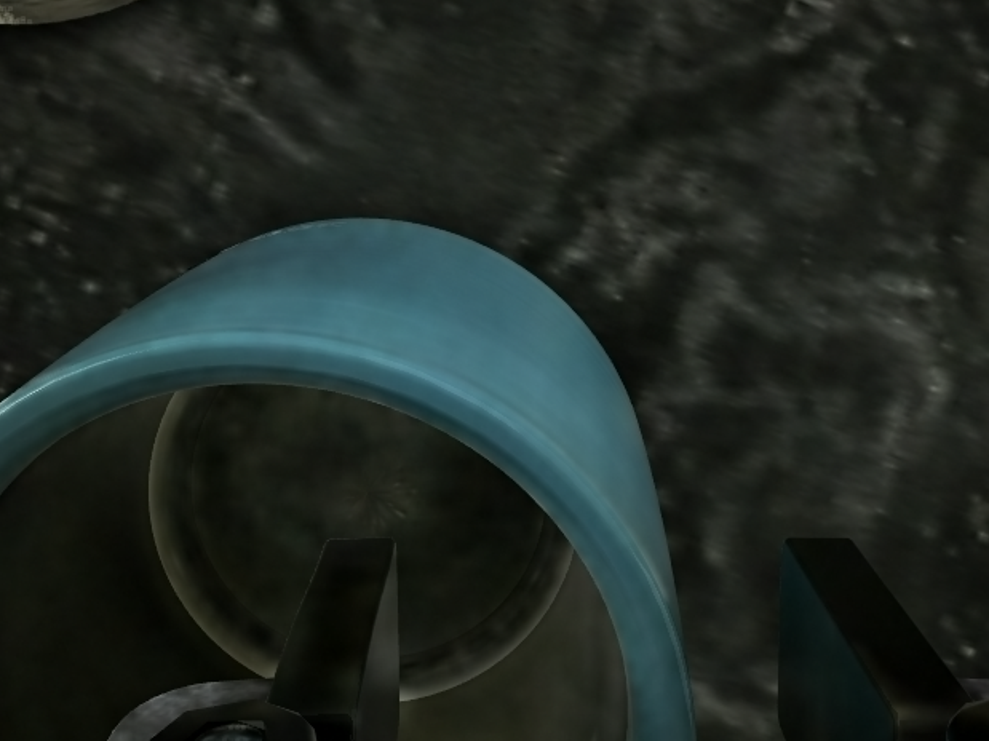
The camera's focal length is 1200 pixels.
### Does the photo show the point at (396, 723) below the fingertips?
Yes.

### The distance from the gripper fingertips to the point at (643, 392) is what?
7.0cm.

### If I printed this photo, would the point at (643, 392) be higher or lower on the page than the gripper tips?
Higher.

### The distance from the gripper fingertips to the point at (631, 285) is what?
7.3cm.

